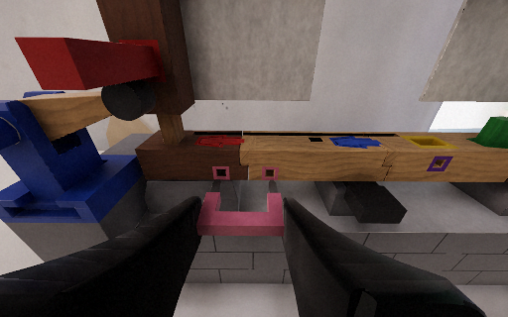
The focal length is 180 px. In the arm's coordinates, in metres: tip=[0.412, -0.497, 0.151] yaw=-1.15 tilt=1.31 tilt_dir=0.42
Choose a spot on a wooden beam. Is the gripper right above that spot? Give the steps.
Wooden beam: at (481, 160)
Going straight down, the gripper lands at: (245, 305)
Gap right in the picture ~ 0.166 m
Gap up in the picture ~ 0.038 m
Picture right, in the arm's axes = (cos(yaw), sin(yaw)) = (cos(-1.15), sin(-1.15)) = (0.408, -0.913)
Picture up, in the arm's axes = (-sin(yaw), cos(yaw)) = (0.913, 0.408)
Move = gap right * picture right + gap up * picture up = 0.166 * (0.408, -0.913) + 0.038 * (0.913, 0.408) = (0.102, -0.136) m
Goal = tip + move = (0.412, -0.497) + (0.102, -0.136) = (0.514, -0.633) m
Distance to move = sqrt(0.102**2 + (-0.136)**2) = 0.170 m
Lined up (within 0.02 m)? 0.170 >= 0.02, so no
